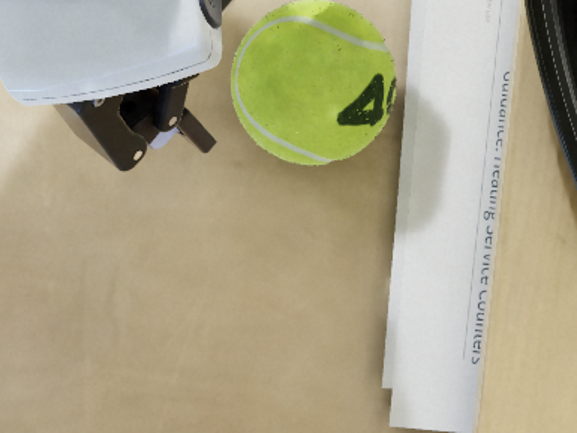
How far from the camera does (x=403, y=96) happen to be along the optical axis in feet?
2.725

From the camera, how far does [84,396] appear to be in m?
0.819

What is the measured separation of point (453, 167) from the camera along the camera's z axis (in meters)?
0.822

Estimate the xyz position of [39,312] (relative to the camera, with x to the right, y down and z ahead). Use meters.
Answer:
(-0.104, 0.040, 0.819)

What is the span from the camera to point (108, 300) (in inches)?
32.32

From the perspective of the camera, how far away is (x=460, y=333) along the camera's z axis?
2.687ft

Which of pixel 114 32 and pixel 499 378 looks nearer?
pixel 114 32

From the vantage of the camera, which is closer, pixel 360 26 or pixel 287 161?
pixel 360 26

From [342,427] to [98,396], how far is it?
4.05 inches

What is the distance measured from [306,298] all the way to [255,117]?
9.1 centimetres

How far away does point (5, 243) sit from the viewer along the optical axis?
82.0 cm

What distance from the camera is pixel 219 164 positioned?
32.51 inches

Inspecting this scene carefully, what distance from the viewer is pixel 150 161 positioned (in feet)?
2.705

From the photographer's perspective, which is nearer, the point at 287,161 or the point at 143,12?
the point at 143,12

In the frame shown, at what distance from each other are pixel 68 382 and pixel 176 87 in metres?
0.174

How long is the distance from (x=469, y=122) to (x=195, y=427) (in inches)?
6.78

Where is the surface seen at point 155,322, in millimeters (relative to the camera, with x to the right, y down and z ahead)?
(-56, 45, 821)
